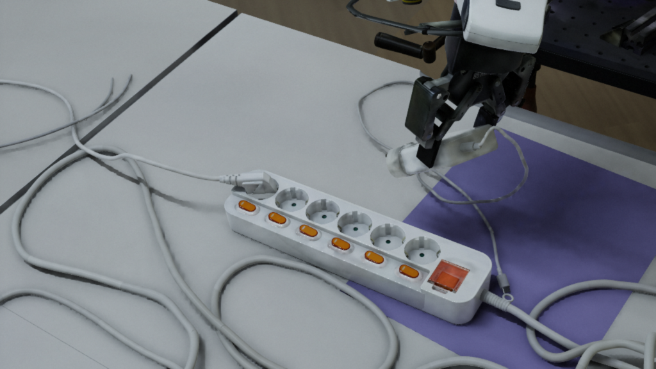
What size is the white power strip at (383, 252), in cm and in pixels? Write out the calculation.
True size ≈ 34.3 cm
Opposite edges: (231, 189), (508, 305)
Apparent size = √((508 − 231)² + (305 − 189)²) = 300 px
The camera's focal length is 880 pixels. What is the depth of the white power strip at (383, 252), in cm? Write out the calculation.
Distance from the camera = focal length × true size ÷ apparent size = 880 × 34.3 ÷ 300 = 100.6 cm
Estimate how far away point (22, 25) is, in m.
1.40
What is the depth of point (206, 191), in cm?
109.4
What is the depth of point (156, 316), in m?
0.96
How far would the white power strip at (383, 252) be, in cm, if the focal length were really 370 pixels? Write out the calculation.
Distance from the camera = focal length × true size ÷ apparent size = 370 × 34.3 ÷ 300 = 42.3 cm
